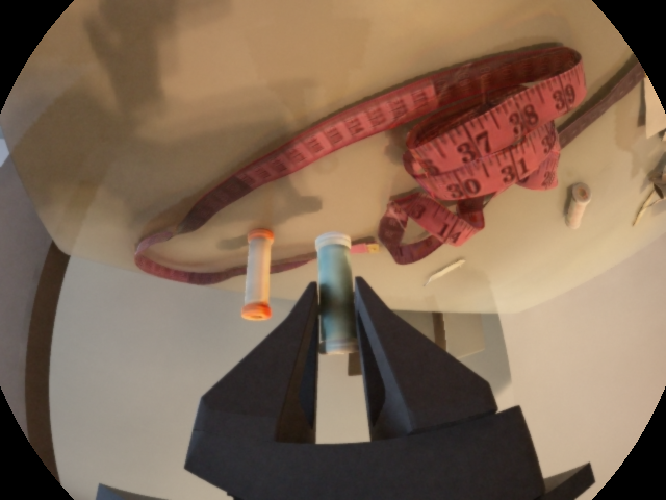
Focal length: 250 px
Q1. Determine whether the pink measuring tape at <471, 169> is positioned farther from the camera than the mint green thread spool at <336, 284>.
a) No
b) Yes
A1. a) No

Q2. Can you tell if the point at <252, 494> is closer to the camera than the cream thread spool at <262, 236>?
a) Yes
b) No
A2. a) Yes

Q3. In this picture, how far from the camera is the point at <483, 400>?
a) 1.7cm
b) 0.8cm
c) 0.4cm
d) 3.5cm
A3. d) 3.5cm

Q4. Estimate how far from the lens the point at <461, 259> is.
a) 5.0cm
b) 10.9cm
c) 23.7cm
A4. c) 23.7cm

